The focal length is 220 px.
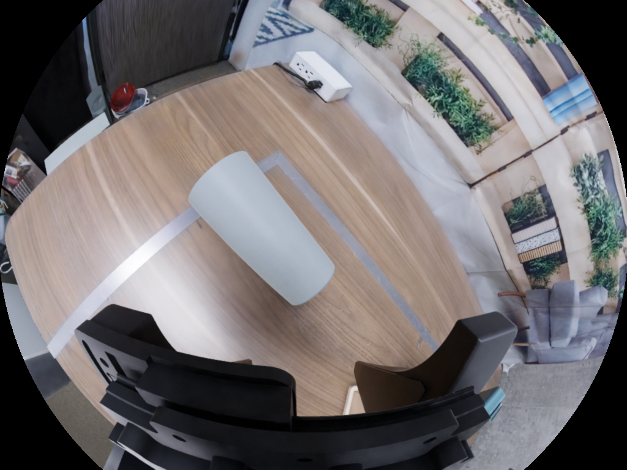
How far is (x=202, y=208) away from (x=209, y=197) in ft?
0.053

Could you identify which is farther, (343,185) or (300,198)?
(343,185)

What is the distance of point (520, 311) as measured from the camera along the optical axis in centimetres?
45.8

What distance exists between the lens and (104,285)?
0.561 ft

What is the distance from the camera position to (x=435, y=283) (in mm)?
441

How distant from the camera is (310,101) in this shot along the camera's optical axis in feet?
1.310

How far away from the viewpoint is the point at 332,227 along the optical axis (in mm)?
342

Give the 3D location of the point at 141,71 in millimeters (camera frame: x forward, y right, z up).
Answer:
(850, -1189, 1130)

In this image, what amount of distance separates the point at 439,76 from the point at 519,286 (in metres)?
0.576

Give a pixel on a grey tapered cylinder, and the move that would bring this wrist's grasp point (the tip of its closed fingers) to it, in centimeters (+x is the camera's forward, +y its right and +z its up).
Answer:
(296, 276), offset (8.4, -1.0, 5.2)

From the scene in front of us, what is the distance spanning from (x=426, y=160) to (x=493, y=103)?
211mm

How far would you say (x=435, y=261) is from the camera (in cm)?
45.9

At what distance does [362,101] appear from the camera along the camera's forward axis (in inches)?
17.31

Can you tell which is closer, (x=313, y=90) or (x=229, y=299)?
(x=229, y=299)

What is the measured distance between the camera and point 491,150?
31.7 centimetres

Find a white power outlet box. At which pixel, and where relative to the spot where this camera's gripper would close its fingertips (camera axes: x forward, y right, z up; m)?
(327, 89), offset (0.254, 0.038, 0.405)

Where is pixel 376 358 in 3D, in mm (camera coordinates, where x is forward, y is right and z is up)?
(320, 109, -212)

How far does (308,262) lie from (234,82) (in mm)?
364

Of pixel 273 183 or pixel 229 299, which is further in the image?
pixel 273 183
